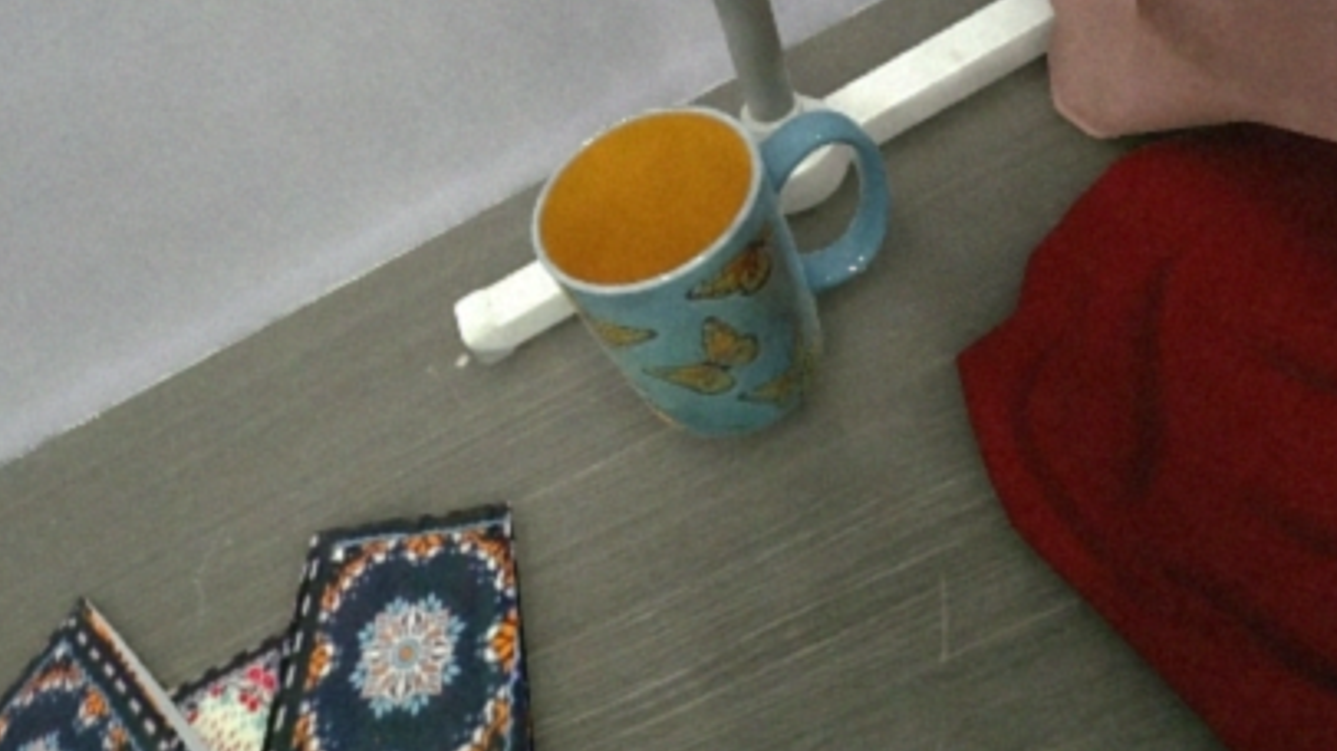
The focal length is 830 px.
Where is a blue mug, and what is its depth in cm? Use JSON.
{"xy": [610, 235], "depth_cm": 34.8}
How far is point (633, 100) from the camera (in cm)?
52.5
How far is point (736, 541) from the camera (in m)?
0.325
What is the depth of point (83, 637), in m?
0.432
